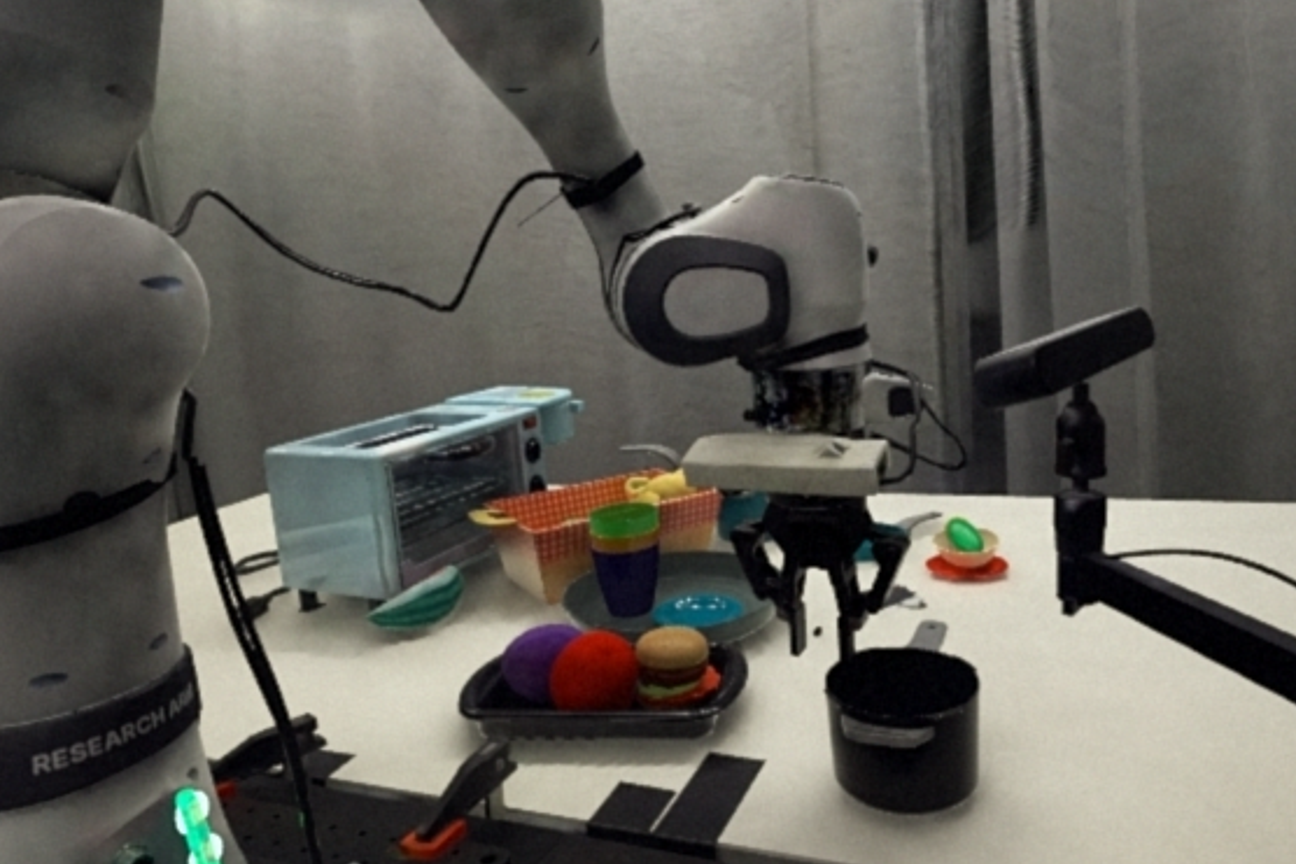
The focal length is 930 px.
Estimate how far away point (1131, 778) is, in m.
0.685
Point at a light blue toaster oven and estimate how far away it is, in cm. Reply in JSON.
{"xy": [376, 492], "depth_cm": 105.7}
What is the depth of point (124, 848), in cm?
45.8
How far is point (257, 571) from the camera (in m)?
1.327
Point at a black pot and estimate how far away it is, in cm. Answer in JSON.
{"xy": [924, 760], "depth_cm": 64.2}
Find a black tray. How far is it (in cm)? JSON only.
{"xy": [677, 725], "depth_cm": 77.6}
